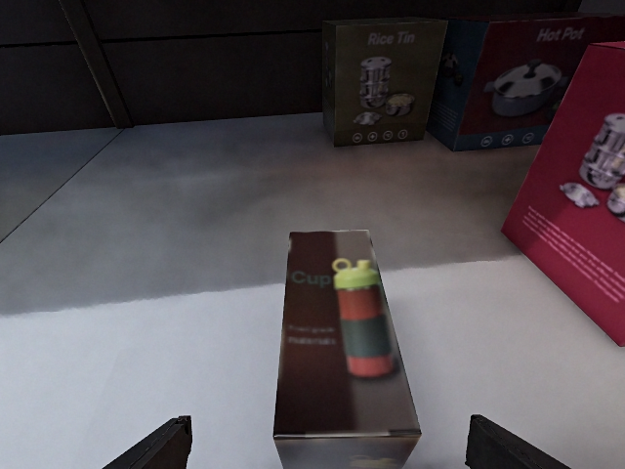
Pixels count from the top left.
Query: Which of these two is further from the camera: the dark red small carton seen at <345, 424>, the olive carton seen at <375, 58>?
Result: olive carton
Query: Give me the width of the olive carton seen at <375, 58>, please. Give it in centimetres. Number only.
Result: 17.7
